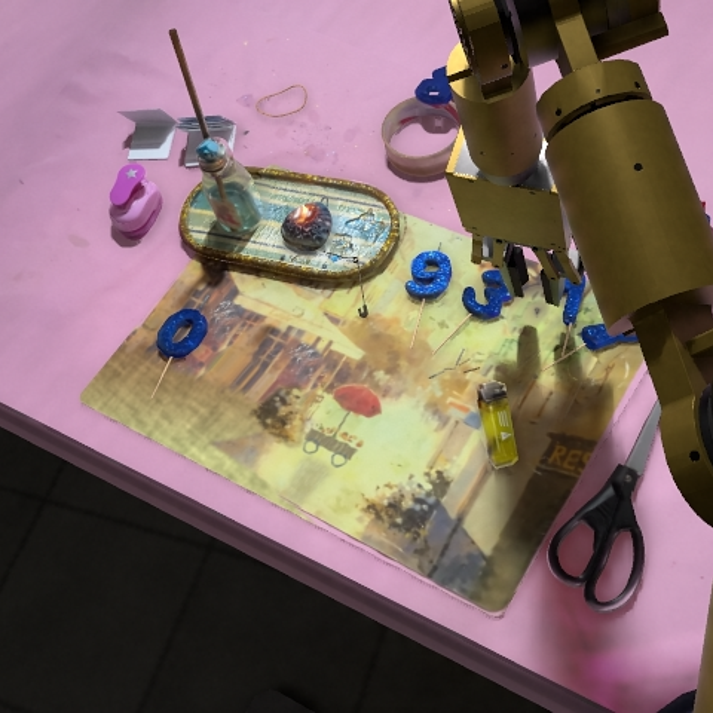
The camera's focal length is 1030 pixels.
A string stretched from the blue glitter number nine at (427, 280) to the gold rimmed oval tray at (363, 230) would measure 3.7 in.
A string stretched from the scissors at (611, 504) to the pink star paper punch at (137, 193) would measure 23.0 in.
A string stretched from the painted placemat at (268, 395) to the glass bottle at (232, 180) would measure 8.6 in.
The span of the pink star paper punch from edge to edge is 2.2 in.
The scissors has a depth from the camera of 34.0 in.
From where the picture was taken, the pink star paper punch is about 42.6 in away.
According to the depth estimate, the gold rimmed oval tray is 41.2 in from the camera.
